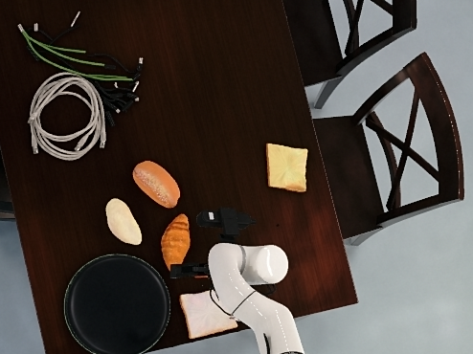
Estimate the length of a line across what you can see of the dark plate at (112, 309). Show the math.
Physical span ~ 25.4 cm
Edge pixels: (66, 306), (170, 306)
Apparent span = 170 - 66 = 104 px
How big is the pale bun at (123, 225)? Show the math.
Physical span ~ 12.1 cm
Edge pixels: (110, 200), (133, 243)
Apparent span = sqrt((133 - 110)**2 + (243 - 200)**2) = 49 px
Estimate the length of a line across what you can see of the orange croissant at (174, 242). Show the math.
Physical span ~ 7.1 cm
Edge pixels: (160, 242), (189, 242)
Apparent span = 189 - 160 = 29 px
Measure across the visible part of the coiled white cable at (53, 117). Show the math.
Physical span ~ 19.4 cm
Edge pixels: (27, 122), (103, 110)
Apparent span = sqrt((103 - 27)**2 + (122 - 110)**2) = 77 px
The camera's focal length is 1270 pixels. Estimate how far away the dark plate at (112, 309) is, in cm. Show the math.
Distance from the camera = focal length * physical span / apparent span = 1270 * 25.4 / 104 = 310.2 cm
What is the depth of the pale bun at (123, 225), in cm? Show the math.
Distance from the camera = focal length * physical span / apparent span = 1270 * 12.1 / 49 = 313.6 cm
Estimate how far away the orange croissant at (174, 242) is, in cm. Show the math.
Distance from the camera = focal length * physical span / apparent span = 1270 * 7.1 / 29 = 310.9 cm
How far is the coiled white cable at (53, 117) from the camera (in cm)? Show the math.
Distance from the camera = focal length * physical span / apparent span = 1270 * 19.4 / 77 = 320.0 cm
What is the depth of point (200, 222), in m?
2.90
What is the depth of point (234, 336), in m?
3.97
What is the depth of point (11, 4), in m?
3.22
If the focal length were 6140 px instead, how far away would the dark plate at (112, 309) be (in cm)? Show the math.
Distance from the camera = focal length * physical span / apparent span = 6140 * 25.4 / 104 = 1499.6 cm
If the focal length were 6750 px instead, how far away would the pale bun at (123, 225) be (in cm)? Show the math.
Distance from the camera = focal length * physical span / apparent span = 6750 * 12.1 / 49 = 1666.8 cm
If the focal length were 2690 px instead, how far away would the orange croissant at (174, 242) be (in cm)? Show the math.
Distance from the camera = focal length * physical span / apparent span = 2690 * 7.1 / 29 = 658.6 cm
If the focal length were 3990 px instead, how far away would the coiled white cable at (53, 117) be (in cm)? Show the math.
Distance from the camera = focal length * physical span / apparent span = 3990 * 19.4 / 77 = 1005.3 cm
